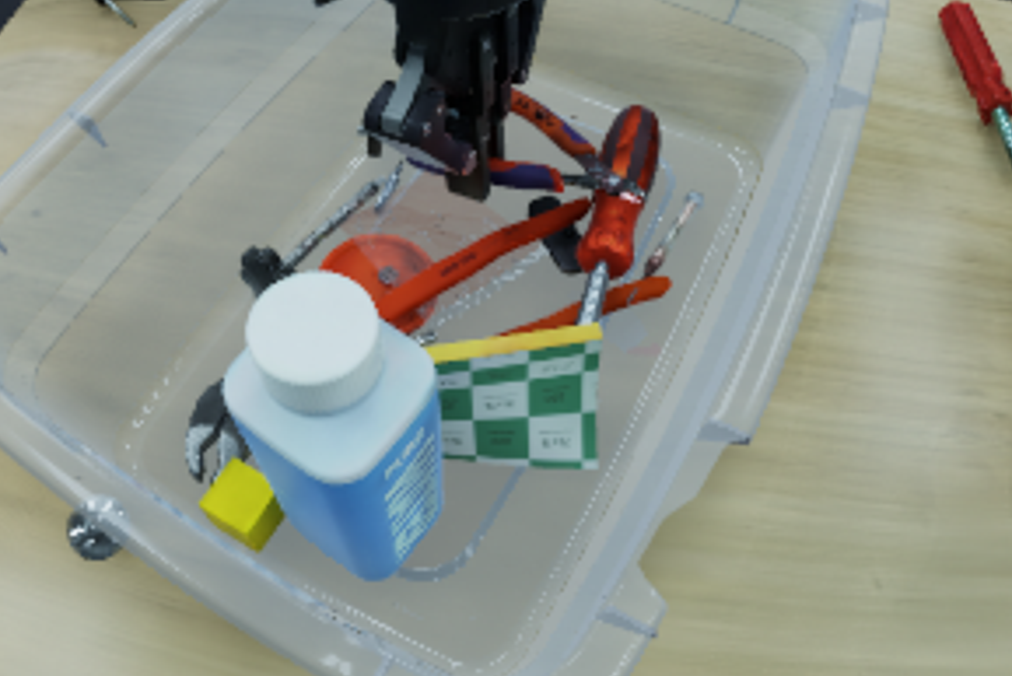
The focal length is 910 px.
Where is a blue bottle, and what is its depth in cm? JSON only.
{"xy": [337, 506], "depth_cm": 27.5}
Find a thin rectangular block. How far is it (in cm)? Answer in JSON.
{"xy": [530, 401], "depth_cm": 36.7}
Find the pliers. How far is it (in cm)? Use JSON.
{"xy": [418, 295], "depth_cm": 42.3}
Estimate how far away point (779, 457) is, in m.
0.39
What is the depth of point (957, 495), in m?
0.38
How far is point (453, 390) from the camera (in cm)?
35.6
